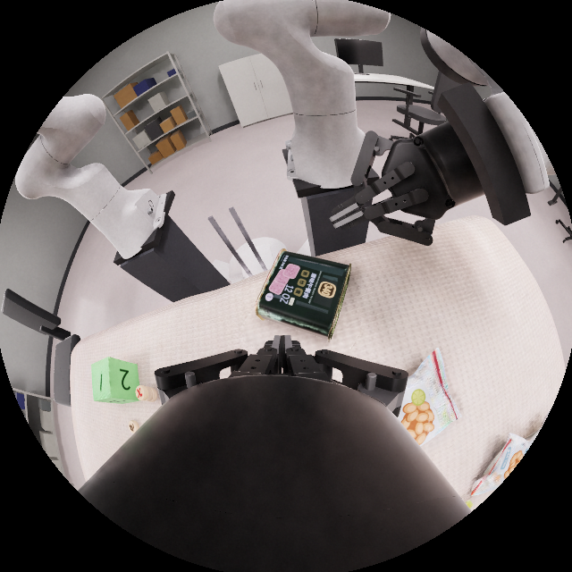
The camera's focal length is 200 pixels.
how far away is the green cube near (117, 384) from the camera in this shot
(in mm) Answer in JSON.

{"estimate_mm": 208}

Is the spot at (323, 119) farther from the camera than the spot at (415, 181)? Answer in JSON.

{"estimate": true}

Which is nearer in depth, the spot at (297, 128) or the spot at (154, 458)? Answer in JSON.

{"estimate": "spot at (154, 458)"}

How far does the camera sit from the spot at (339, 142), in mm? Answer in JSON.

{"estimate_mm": 265}

